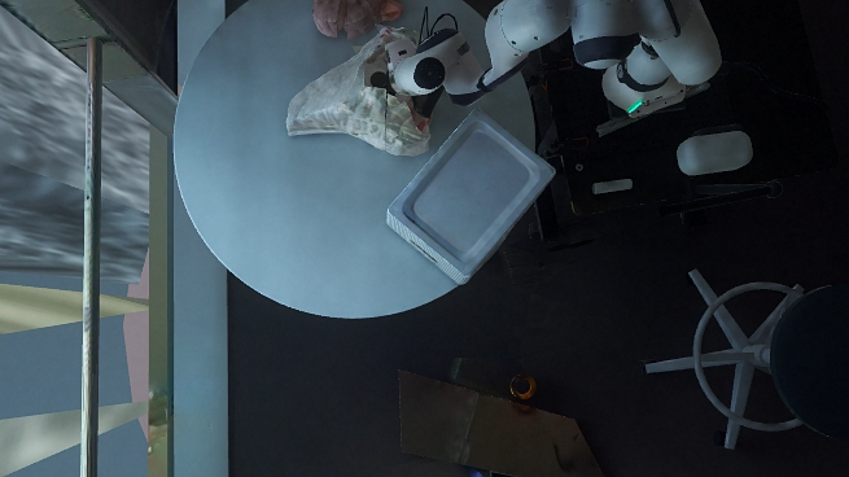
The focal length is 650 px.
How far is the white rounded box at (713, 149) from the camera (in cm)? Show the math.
Physical span ≈ 12.1 cm
Endpoints: (711, 127), (717, 172)
Apparent span = √((717 − 711)² + (172 − 127)²) = 45 px
Depth = focal length × physical span / apparent span = 650 × 12.1 / 45 = 174.8 cm
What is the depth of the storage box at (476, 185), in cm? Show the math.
Physical span ≈ 37.5 cm
Endpoints: (421, 252), (516, 138)
Apparent span = √((516 − 421)² + (252 − 138)²) = 148 px
Depth = focal length × physical span / apparent span = 650 × 37.5 / 148 = 164.7 cm
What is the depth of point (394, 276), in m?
1.757
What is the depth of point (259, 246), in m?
1.763
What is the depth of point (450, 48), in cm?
144.9
